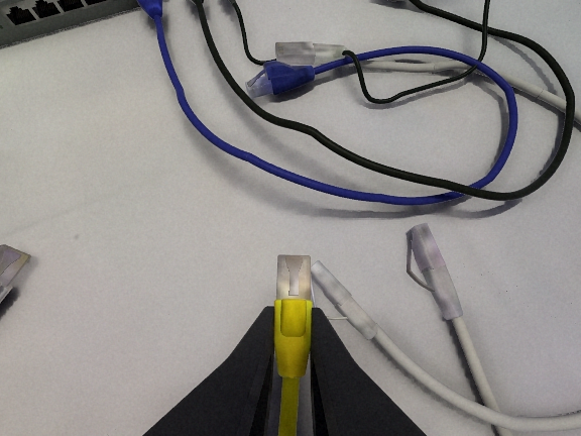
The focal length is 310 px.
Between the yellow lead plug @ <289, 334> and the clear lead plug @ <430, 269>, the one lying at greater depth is the clear lead plug.
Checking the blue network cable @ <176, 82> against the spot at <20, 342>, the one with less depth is the spot at <20, 342>.
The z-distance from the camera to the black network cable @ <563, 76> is seven inches.
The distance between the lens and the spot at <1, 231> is six inches.
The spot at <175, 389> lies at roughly five inches from the camera.
